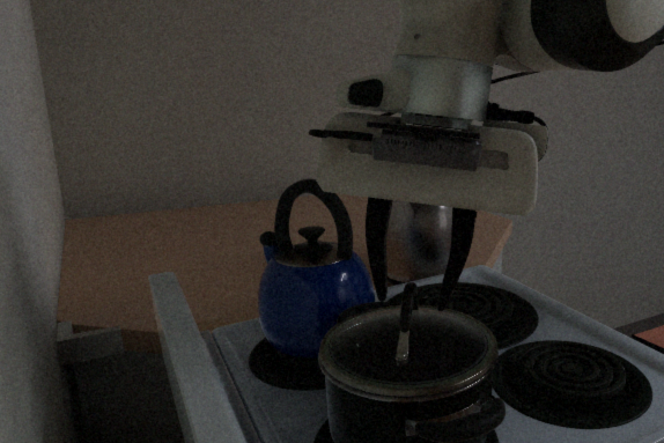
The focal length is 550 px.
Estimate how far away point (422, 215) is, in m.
1.01
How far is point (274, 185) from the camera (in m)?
1.88
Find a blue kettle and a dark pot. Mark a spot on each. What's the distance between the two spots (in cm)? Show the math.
Blue kettle: pixel (288, 285), depth ≈ 67.5 cm
Dark pot: pixel (380, 433), depth ≈ 48.8 cm
Offset in the image plane ≈ 16.8 cm
Depth offset = 67.5 - 48.8 = 18.7 cm
Total distance = √(offset in the image plane² + depth offset²) = √(16.8² + 18.7²) = 25.1 cm
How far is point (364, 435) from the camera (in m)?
0.50
